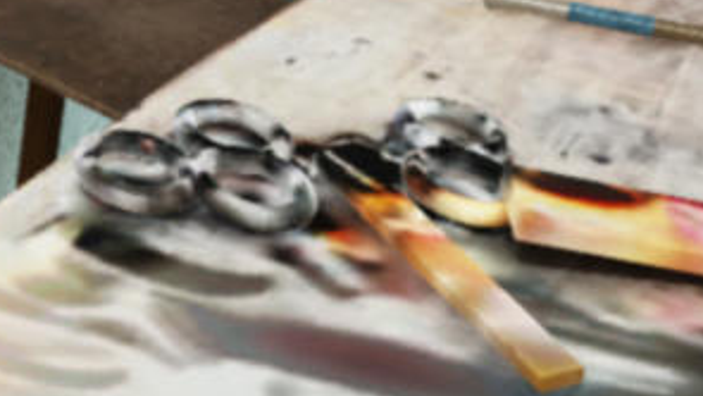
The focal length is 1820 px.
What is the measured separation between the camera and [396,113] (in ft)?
2.423

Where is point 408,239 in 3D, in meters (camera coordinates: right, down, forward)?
(0.021, 0.015, 0.652)

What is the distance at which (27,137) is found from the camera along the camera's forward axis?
1.741 meters

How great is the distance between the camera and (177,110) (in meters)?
0.705

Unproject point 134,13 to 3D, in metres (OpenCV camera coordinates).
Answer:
(-0.188, -0.161, 1.588)

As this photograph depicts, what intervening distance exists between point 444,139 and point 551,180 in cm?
5.6

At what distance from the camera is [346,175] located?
684 mm

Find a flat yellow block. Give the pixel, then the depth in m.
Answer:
(680, 230), 0.671 m

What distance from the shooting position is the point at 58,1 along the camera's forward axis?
157.2cm

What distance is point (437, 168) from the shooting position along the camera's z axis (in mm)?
710

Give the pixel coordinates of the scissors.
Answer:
(222, 206)

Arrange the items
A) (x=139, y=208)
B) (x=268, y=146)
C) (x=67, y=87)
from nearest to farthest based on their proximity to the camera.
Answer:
(x=139, y=208) < (x=268, y=146) < (x=67, y=87)

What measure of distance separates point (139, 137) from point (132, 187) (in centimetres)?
3.8

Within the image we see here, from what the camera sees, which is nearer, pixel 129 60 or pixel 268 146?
pixel 268 146

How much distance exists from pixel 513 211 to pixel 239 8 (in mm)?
1014

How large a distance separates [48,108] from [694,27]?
37.87 inches

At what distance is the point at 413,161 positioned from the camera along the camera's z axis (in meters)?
0.694

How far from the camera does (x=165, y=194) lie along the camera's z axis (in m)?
0.649

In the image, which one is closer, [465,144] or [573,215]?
[573,215]
